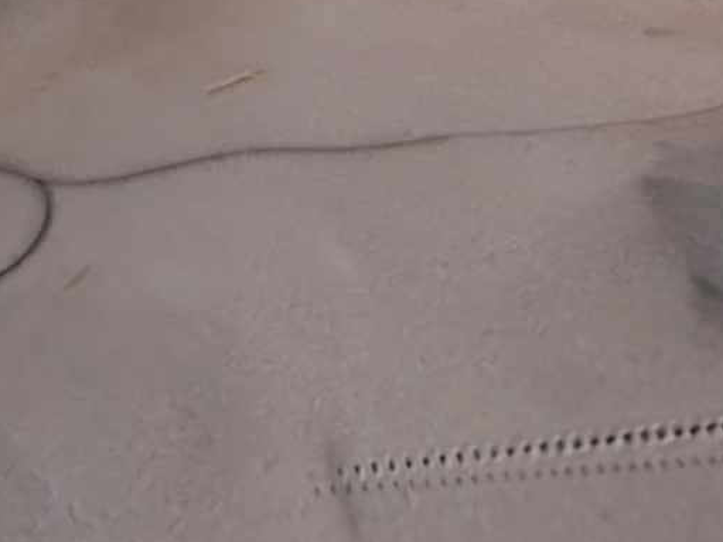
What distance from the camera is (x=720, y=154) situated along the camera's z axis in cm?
115.5

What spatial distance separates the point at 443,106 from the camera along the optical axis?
52.40 inches

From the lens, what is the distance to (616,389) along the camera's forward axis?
1.016 m

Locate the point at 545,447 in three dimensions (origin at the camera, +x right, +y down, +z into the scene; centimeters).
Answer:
(26.3, 24.9, 100.4)

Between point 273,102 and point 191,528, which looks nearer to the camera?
point 191,528

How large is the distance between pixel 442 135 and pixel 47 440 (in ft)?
2.571

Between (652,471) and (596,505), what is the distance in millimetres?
92

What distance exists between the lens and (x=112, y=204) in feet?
4.514

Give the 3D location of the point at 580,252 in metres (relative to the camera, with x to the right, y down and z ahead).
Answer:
(0.361, -0.030, 1.129)

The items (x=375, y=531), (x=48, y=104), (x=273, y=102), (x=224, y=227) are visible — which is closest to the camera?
(x=375, y=531)

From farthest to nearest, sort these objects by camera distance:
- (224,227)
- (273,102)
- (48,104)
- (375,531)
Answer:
(48,104), (273,102), (224,227), (375,531)

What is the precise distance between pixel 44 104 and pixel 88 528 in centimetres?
84.9

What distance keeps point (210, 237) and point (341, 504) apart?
0.517 metres

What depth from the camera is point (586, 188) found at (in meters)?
1.182

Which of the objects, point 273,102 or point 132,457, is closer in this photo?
point 132,457

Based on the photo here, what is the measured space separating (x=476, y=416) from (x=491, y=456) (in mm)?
61

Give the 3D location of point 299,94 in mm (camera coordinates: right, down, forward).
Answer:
(-115, -349, 1418)

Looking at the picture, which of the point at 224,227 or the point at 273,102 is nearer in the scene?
the point at 224,227

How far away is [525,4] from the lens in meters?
1.416

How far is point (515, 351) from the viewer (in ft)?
3.537

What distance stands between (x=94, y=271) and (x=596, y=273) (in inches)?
33.16

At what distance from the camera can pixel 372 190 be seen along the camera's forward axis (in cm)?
127.4

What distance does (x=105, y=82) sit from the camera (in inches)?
60.37
